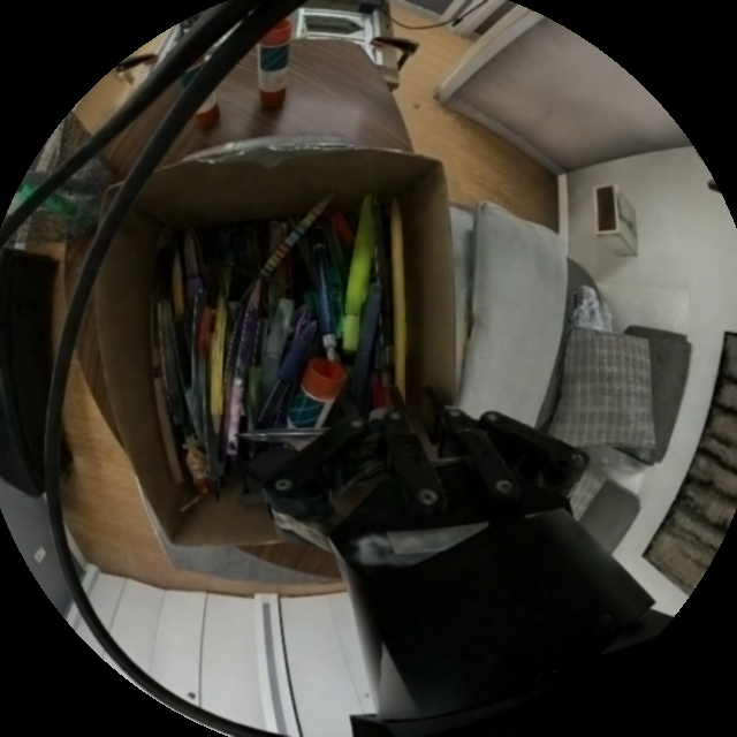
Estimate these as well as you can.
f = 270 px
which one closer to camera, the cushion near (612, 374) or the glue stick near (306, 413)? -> glue stick
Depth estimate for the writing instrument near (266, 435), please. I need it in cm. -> 17
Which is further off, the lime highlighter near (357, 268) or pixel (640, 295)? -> pixel (640, 295)
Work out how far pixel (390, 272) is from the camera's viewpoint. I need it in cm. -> 18
